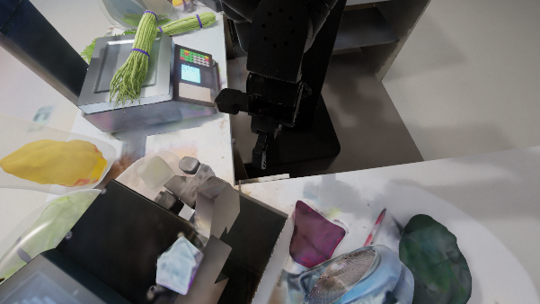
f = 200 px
### Estimate the camera's range to the magenta cloth @ <314, 233>. (Unit: cm) Leave out the unit.
60.2

### Is it the case that the spot at <331, 102> lies farther from the camera than the spot at <413, 273>? Yes or no?
yes

### whats closer to the camera the spot at <355, 140> or the spot at <433, 258>
spot at <433, 258>

